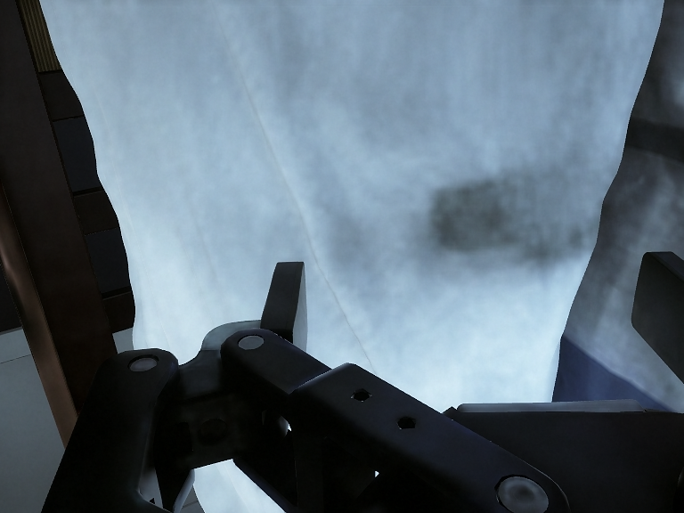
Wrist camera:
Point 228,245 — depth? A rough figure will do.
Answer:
Close to 22 cm.
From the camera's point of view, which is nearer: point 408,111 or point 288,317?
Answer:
Looks like point 288,317.
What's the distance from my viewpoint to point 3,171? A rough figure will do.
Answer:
The depth is 49 cm.
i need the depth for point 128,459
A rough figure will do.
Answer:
About 9 cm from the camera.
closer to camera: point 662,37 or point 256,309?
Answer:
Pretty sure it's point 662,37.
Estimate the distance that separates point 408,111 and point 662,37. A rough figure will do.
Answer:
Roughly 8 cm in a straight line.
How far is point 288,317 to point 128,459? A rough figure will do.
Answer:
I get 5 cm.
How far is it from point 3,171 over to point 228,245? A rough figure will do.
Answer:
Roughly 36 cm in a straight line.
